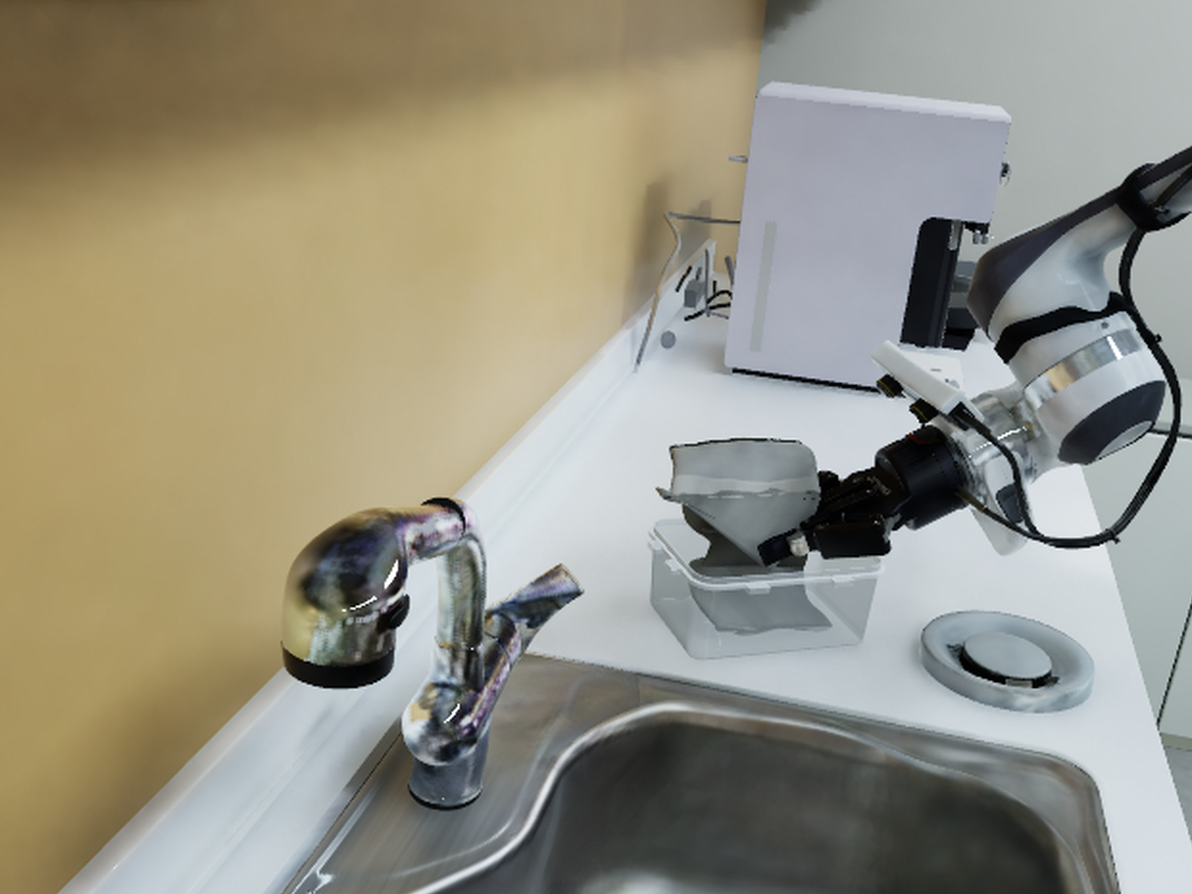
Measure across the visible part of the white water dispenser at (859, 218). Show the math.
True span: about 39.5 cm
Edge pixels: (838, 388), (875, 92)
Span in pixels = sqrt((875 - 838)^2 + (388 - 92)^2) = 298 px
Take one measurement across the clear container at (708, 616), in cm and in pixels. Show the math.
True span: about 18.6 cm
Edge pixels: (652, 582), (866, 623)
Span in pixels = sqrt((866 - 652)^2 + (623 - 582)^2) = 218 px
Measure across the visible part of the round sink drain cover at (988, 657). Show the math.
True span: about 14.1 cm
Edge pixels: (921, 644), (1093, 678)
Span in pixels = sqrt((1093 - 921)^2 + (678 - 644)^2) = 175 px
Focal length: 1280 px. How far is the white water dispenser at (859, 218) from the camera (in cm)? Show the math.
Depth = focal length * true span / span in pixels = 1280 * 39.5 / 298 = 169.7 cm
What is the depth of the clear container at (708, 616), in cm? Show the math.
Depth = focal length * true span / span in pixels = 1280 * 18.6 / 218 = 109.2 cm
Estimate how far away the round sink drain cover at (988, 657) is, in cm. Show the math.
Depth = focal length * true span / span in pixels = 1280 * 14.1 / 175 = 103.1 cm
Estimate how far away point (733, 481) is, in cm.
104.6
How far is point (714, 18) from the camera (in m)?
2.098
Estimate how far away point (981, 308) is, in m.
1.007
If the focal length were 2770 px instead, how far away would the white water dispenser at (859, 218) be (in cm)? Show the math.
Depth = focal length * true span / span in pixels = 2770 * 39.5 / 298 = 367.2 cm
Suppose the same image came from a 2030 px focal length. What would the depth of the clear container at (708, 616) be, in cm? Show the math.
Depth = focal length * true span / span in pixels = 2030 * 18.6 / 218 = 173.2 cm
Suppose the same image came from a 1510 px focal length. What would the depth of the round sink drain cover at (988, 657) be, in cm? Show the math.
Depth = focal length * true span / span in pixels = 1510 * 14.1 / 175 = 121.7 cm
